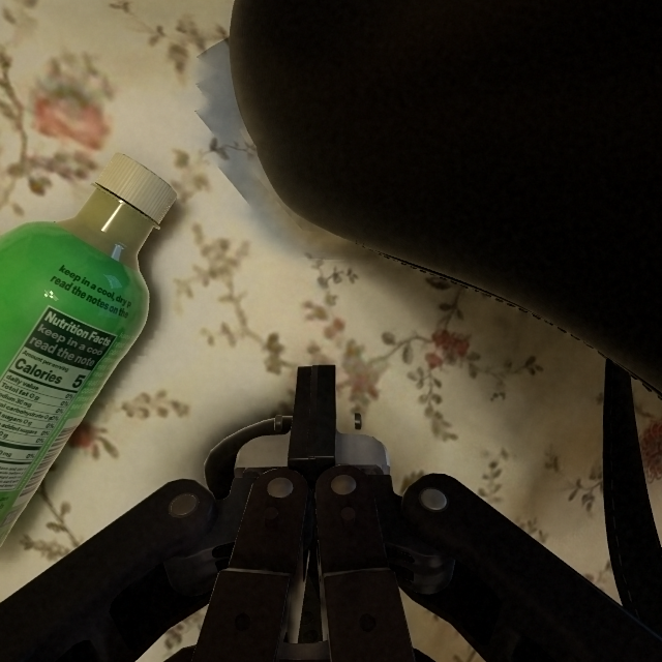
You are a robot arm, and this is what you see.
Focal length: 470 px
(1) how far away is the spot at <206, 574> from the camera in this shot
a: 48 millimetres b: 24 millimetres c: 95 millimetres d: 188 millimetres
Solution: c: 95 millimetres
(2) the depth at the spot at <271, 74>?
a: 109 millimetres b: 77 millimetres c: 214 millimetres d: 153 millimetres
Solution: d: 153 millimetres
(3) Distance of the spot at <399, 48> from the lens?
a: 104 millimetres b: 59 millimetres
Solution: a: 104 millimetres
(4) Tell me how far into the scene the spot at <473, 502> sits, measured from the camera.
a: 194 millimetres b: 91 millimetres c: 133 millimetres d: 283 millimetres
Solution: b: 91 millimetres
